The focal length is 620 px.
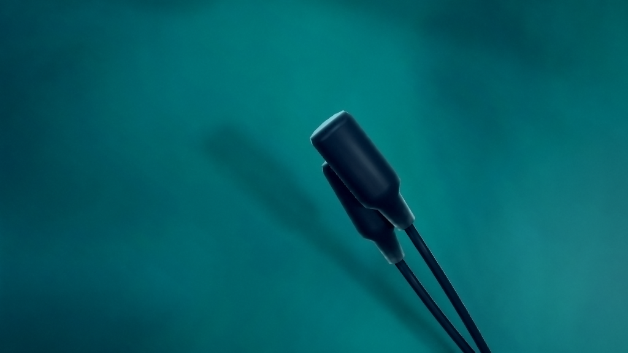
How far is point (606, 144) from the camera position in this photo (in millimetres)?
214

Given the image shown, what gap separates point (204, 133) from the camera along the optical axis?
0.688 feet

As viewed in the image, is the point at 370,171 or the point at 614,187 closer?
the point at 370,171

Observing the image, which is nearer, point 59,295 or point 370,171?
point 370,171

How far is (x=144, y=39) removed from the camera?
212 mm

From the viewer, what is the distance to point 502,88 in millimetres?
214

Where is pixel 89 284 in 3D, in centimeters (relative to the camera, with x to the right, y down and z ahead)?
(-7.4, 3.6, 20.5)

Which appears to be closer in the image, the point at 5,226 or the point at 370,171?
the point at 370,171

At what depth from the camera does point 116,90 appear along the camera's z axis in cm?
21.0

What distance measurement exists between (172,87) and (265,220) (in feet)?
0.182

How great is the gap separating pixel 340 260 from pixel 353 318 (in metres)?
0.020

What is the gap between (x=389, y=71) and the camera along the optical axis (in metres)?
0.214

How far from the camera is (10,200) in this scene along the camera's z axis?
8.11 inches

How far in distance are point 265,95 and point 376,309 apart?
0.081 m

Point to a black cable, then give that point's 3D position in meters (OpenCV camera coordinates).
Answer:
(375, 182), at (0.016, 0.002, 0.163)

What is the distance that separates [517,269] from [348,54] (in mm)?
93

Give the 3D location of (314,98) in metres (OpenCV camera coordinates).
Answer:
(0.000, -0.027, 0.212)

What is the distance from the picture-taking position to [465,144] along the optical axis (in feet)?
0.696
